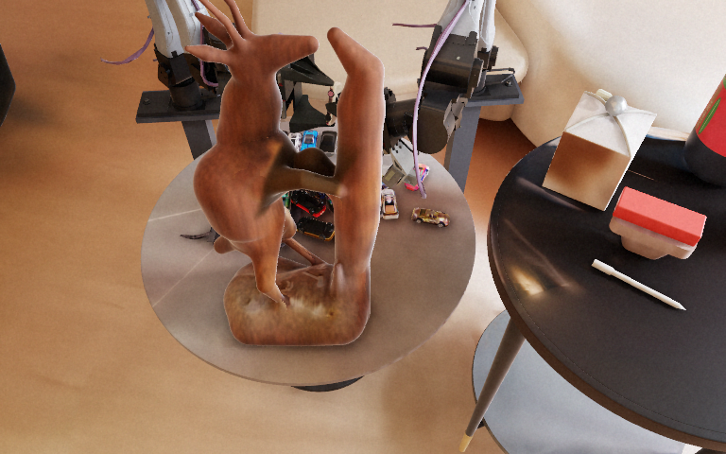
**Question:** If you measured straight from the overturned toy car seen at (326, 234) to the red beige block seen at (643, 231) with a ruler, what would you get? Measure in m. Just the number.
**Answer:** 0.497

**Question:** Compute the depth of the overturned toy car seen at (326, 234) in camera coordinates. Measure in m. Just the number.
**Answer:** 0.970

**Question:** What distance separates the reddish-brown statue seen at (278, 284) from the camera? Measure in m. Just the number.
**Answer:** 0.837

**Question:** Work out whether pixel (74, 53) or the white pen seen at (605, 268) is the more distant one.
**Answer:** pixel (74, 53)

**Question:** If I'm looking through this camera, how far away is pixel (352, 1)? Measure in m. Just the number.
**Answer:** 1.679

